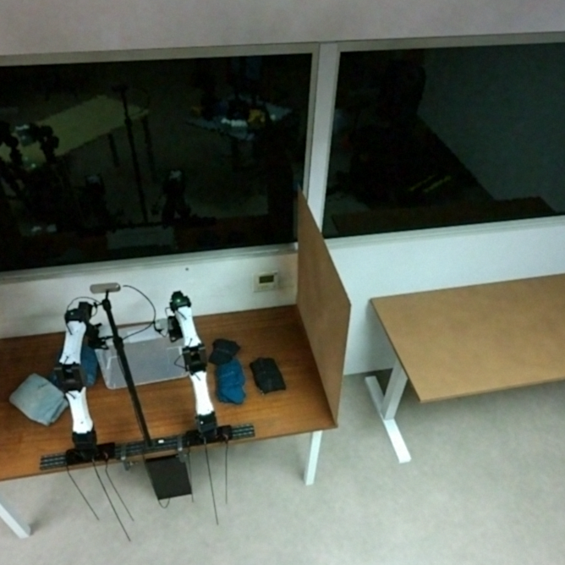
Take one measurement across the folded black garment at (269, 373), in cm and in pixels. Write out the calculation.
True span ≈ 13.3 cm
Edges: (253, 380), (279, 370)
Apparent span = √((279 - 253)² + (380 - 370)²) = 28 px
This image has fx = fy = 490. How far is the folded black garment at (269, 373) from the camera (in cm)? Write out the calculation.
Distance = focal length · true span / apparent span = 490 · 13.3 / 28 = 232.8 cm
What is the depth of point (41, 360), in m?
2.43
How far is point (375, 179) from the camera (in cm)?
233.1
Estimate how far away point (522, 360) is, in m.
2.49
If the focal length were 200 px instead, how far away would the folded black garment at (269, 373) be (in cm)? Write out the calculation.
Distance = focal length · true span / apparent span = 200 · 13.3 / 28 = 95.0 cm
